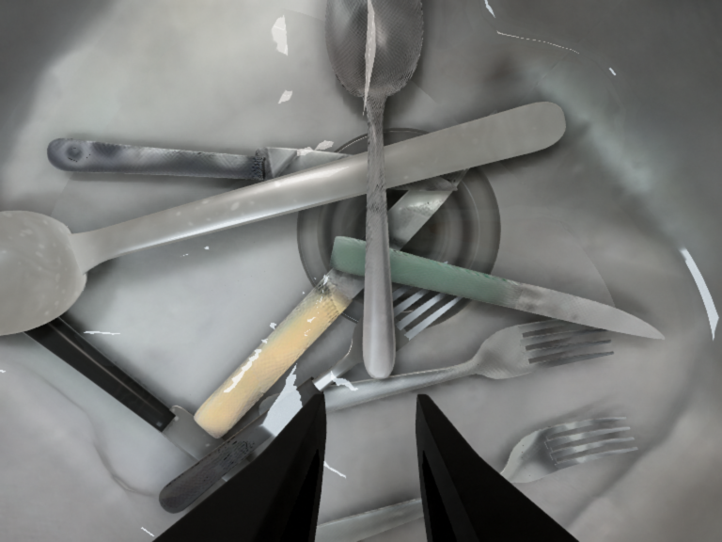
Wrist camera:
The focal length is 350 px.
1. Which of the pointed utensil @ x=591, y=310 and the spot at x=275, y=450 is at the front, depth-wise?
The spot at x=275, y=450
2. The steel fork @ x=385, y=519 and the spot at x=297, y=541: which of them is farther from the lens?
The steel fork @ x=385, y=519
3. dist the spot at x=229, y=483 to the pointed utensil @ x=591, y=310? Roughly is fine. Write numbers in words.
Sixteen centimetres
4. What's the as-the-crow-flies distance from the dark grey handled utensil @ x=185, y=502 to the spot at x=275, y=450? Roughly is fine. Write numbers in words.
Fourteen centimetres
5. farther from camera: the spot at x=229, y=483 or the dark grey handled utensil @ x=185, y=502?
The dark grey handled utensil @ x=185, y=502
